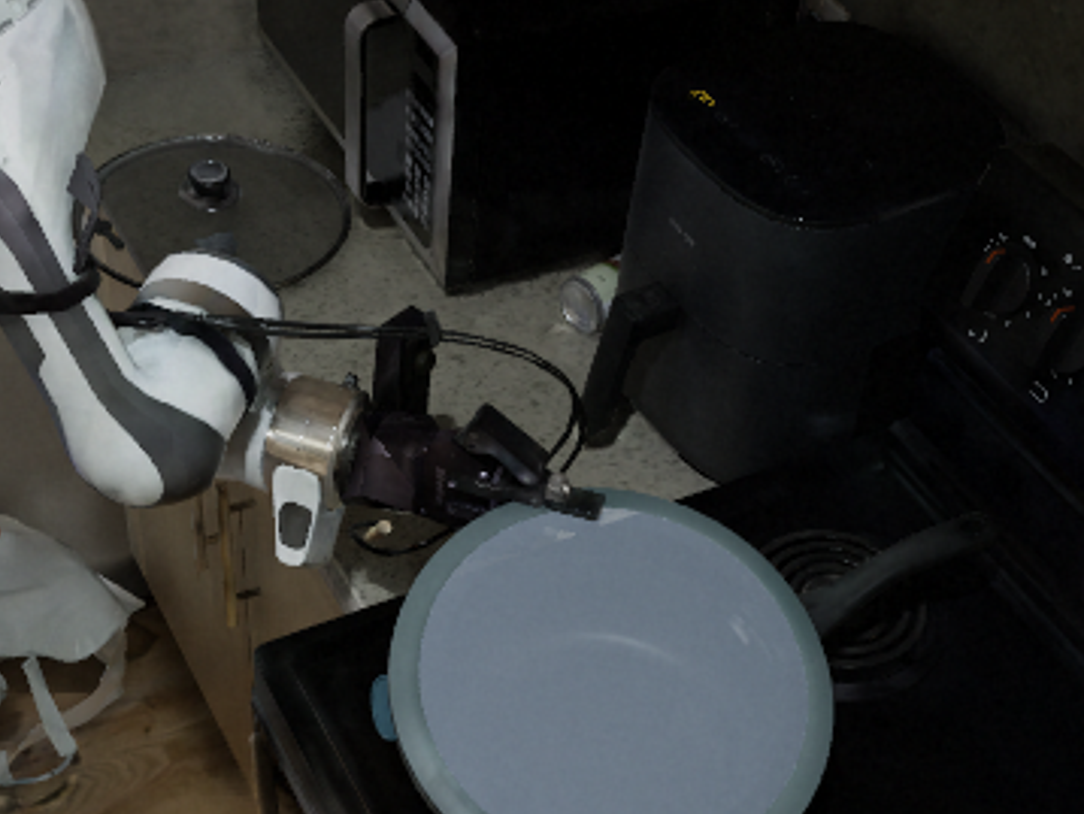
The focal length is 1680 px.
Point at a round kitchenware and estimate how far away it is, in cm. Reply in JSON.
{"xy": [588, 658], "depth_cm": 108.4}
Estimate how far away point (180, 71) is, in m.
1.814
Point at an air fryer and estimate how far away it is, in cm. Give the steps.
Pixel: (761, 422)
Endpoints: (603, 332), (856, 421)
Size in the image = √((856 − 603)² + (421 − 332)²) = 268 px
True size ≈ 22.4 cm
Distance = focal length × true size ÷ size in the image = 1680 × 22.4 ÷ 268 = 140.4 cm
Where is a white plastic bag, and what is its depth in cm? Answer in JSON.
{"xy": [1, 603], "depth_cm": 200.5}
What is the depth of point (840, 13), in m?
1.535
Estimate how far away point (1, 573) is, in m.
2.051
